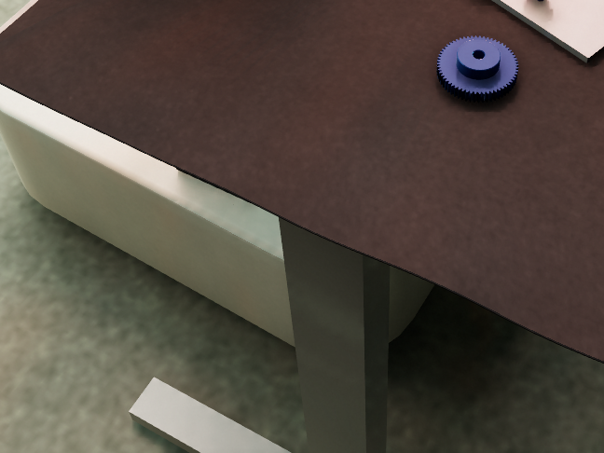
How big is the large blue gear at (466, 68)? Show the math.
Real size: about 6.3 cm
Opposite edges: (436, 68), (518, 68)
Size in pixels = 518 - 436 = 82 px
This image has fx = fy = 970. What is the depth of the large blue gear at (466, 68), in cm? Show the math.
Depth = focal length * real size / size in pixels = 970 * 6.3 / 82 = 74.5 cm
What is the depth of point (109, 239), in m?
1.600
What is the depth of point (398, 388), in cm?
148.4
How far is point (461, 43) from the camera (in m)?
0.758
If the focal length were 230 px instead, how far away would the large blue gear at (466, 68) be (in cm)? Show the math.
Depth = focal length * real size / size in pixels = 230 * 6.3 / 82 = 17.7 cm
